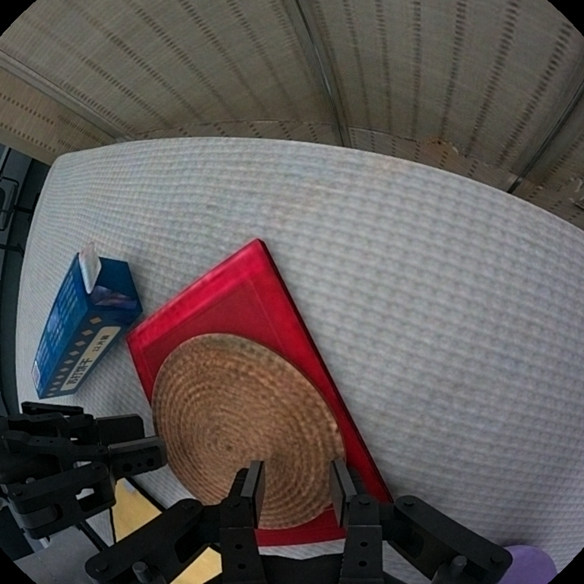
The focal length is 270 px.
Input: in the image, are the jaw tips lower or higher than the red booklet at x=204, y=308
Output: Lower
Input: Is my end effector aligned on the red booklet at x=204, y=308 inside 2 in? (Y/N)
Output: N
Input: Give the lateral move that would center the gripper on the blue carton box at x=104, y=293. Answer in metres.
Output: Left 0.144 m
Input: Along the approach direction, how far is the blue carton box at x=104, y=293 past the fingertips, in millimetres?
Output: About 37 mm
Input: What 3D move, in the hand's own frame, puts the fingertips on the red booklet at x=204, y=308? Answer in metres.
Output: Left 0.064 m, then up 0.096 m, then forward 0.048 m
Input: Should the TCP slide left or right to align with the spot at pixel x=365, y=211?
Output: Right
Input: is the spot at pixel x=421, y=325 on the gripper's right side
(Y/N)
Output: Y
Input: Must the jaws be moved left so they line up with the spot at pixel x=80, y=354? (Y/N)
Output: Y
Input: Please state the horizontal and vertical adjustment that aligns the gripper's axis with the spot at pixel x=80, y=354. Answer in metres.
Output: Left 0.210 m, then up 0.048 m
